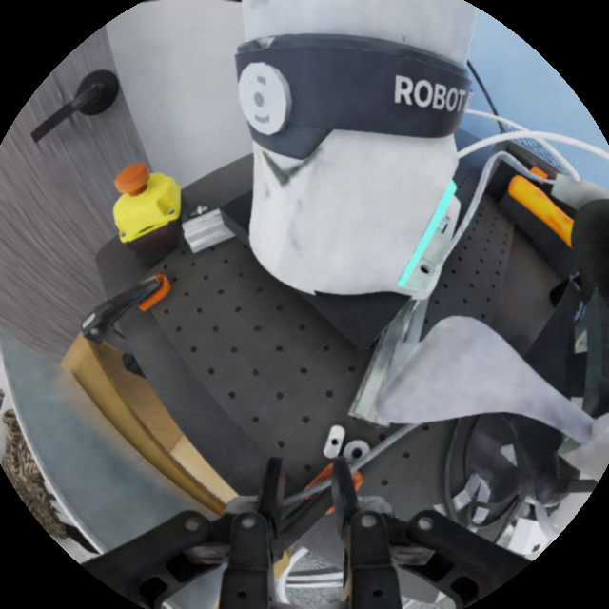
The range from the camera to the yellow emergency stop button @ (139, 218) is 18.7 centimeters.
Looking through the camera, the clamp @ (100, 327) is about 15.9 centimeters away.
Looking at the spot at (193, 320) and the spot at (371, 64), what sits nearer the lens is the spot at (371, 64).
